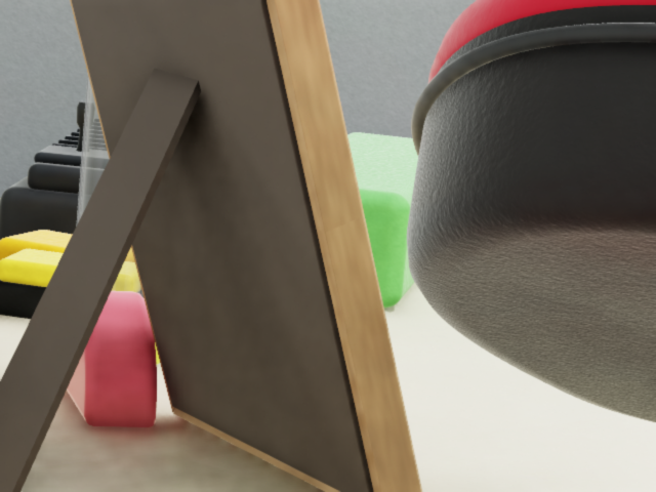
Q: What's the depth of the spot at (12, 92) in this frame in millimeters?
A: 1219 mm
Q: Depth reading at the spot at (397, 56) in millimeters?
A: 1274 mm
Q: Looking from the camera, how much further away is the spot at (5, 178) than the spot at (347, 453) in millimeters?
A: 594 mm
Q: If you measured straight from the spot at (12, 92) to the spot at (393, 163) with a ruler, what would you get in millimeters?
A: 293 mm
Q: distance from the spot at (397, 56) to the spot at (525, 178) in millimeters?
A: 838 mm
Q: Give me the depth of the spot at (393, 163). I need it in millimeters.
A: 1001 mm
Q: Could you check if the spot at (525, 178) is closer to the camera than 1000 mm? Answer yes or no.
A: yes
